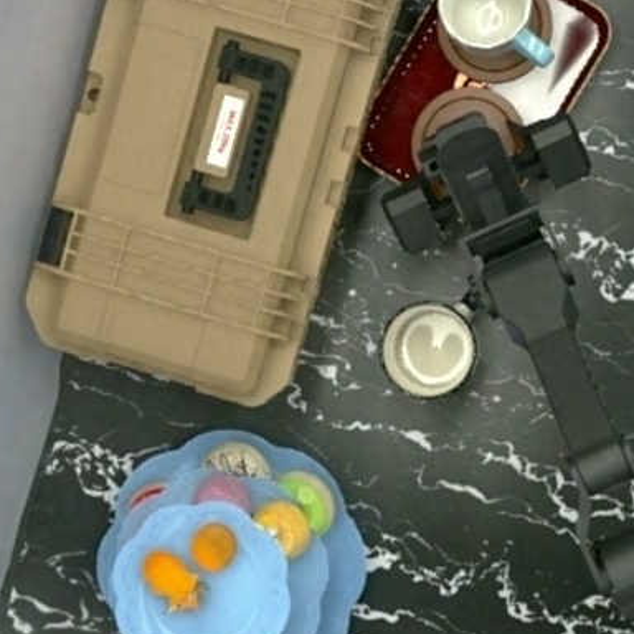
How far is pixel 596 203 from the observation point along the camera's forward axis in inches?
69.99

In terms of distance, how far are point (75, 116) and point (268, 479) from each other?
389mm

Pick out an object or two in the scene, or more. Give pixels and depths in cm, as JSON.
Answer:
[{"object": "orange cookie", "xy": [205, 550], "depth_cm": 161.8}, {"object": "orange pastry", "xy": [162, 570], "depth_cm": 161.3}, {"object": "tan toolbox", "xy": [236, 132], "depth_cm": 160.5}, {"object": "white mug", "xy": [433, 342], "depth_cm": 179.3}]

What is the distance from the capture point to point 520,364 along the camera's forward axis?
1789 millimetres

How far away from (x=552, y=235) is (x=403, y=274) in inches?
11.75

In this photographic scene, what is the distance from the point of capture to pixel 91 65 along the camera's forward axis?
5.427ft

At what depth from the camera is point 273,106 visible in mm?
1600

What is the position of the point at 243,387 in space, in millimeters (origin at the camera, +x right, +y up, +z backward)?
(-63, -61, -1612)

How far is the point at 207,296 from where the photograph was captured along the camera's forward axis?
5.274 ft

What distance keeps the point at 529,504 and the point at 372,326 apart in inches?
9.05

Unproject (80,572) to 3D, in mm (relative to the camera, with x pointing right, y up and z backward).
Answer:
(-235, -253, -1852)

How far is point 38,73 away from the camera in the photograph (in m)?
1.599

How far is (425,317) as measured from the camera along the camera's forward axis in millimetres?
1794

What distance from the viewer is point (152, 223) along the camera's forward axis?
5.303ft

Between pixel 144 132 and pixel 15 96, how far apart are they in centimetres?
11.7
